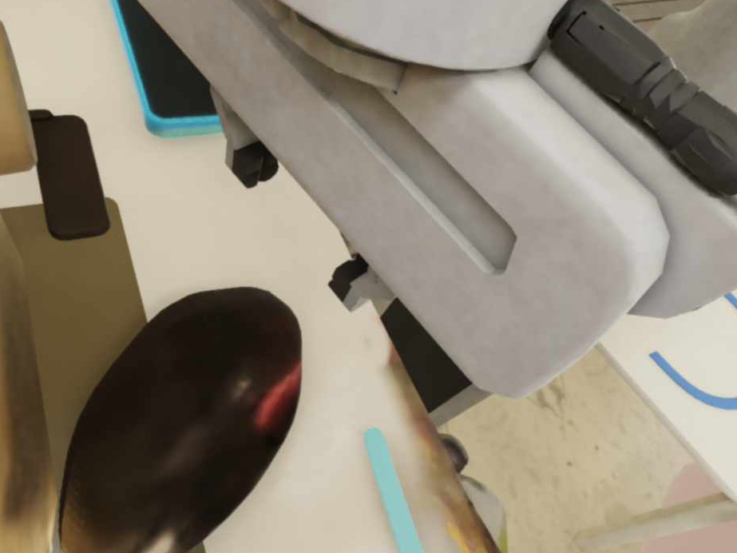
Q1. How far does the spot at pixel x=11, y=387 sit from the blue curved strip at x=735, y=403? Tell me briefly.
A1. Just about 93.0 cm.

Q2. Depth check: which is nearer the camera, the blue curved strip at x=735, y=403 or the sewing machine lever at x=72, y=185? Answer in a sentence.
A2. The sewing machine lever is closest.

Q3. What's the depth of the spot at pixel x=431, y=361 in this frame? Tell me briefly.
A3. Roughly 59.6 cm.

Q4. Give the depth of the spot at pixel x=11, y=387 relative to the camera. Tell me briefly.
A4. 15.8 cm from the camera.

